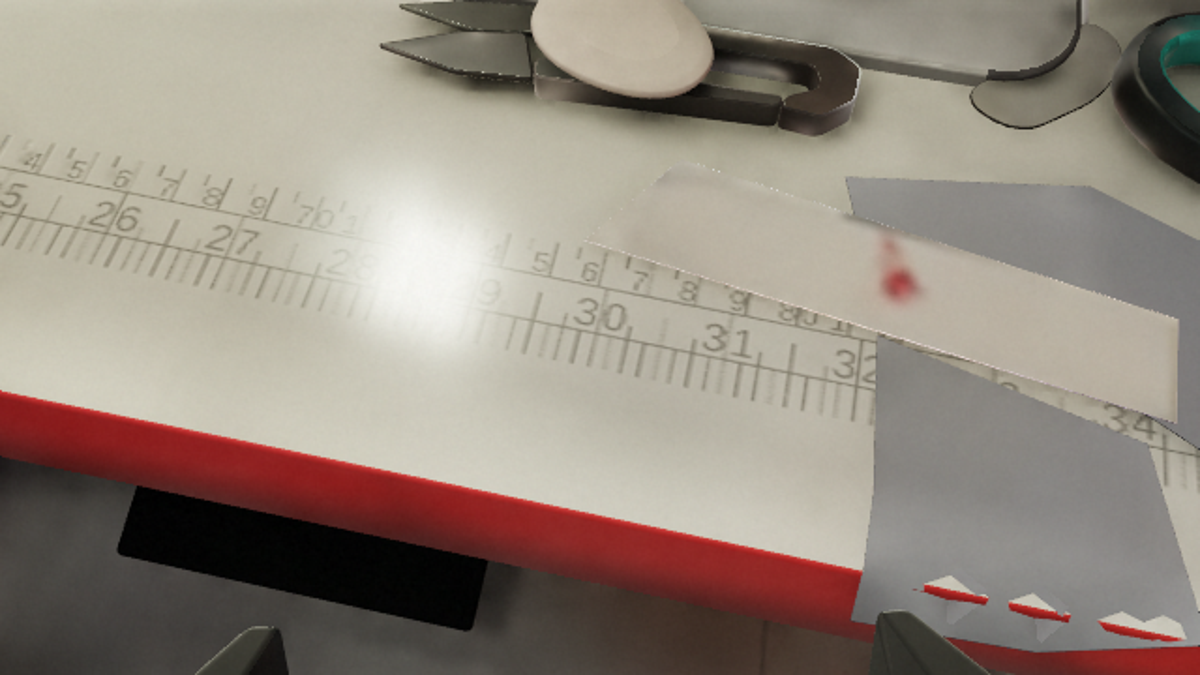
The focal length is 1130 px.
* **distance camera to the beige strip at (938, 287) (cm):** 22
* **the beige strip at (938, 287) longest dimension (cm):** 11
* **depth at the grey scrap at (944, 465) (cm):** 20
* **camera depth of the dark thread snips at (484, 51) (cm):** 24
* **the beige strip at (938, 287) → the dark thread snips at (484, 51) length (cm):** 11
